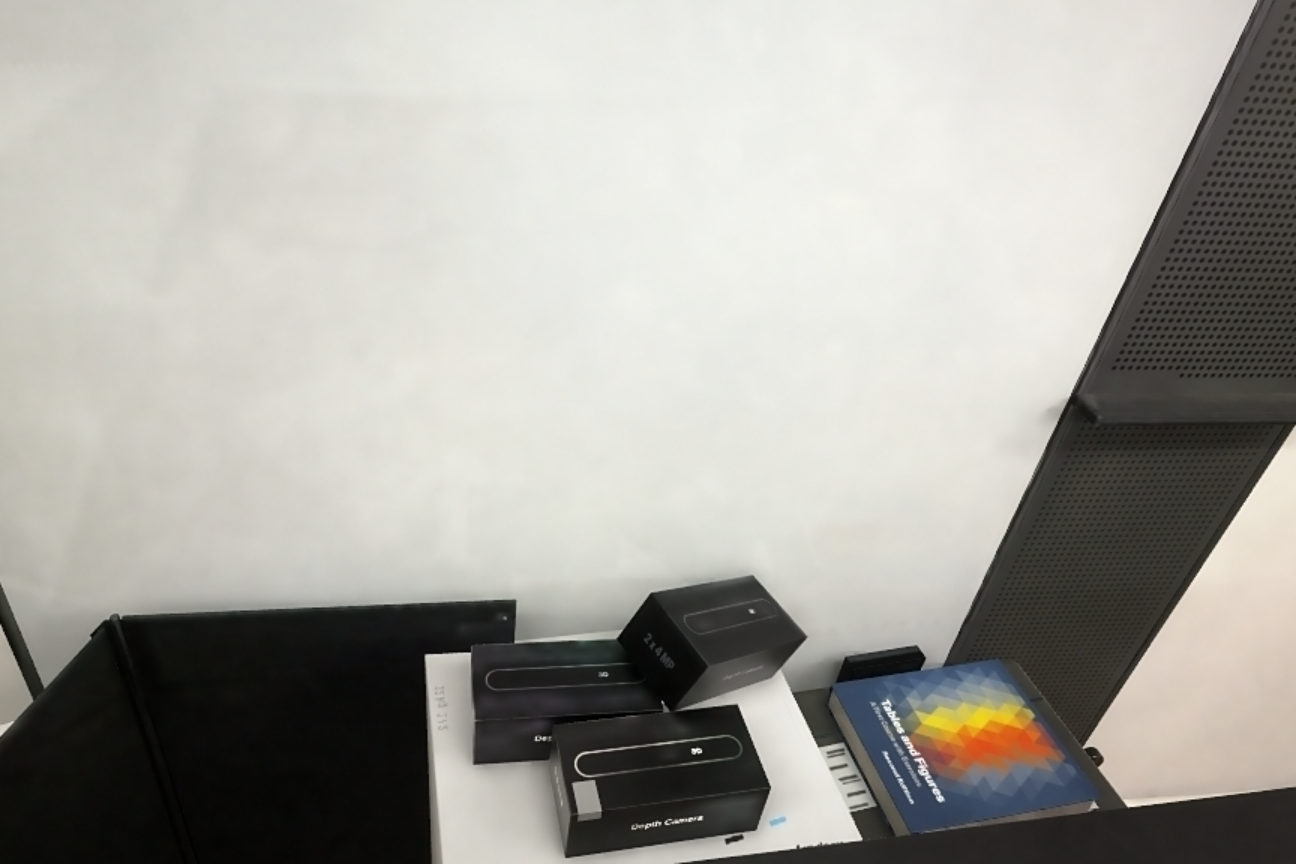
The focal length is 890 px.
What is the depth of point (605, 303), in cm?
85.9
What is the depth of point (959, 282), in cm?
89.5
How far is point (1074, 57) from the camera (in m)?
0.775
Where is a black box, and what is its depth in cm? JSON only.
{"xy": [594, 684], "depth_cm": 95.0}
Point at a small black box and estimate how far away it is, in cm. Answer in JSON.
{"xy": [684, 638], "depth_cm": 91.8}
